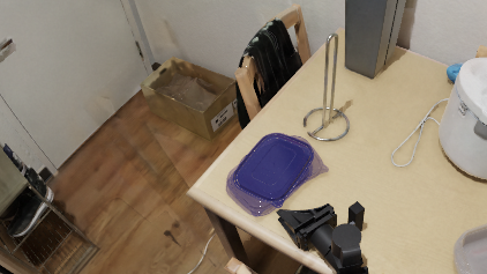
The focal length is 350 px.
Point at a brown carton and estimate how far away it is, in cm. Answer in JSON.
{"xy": [182, 93], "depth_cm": 206.2}
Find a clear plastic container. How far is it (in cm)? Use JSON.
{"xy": [485, 260], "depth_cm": 68.7}
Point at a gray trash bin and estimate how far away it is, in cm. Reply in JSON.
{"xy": [365, 53], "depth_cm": 106.7}
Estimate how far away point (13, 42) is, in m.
1.42
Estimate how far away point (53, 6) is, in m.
1.54
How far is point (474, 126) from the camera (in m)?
0.75
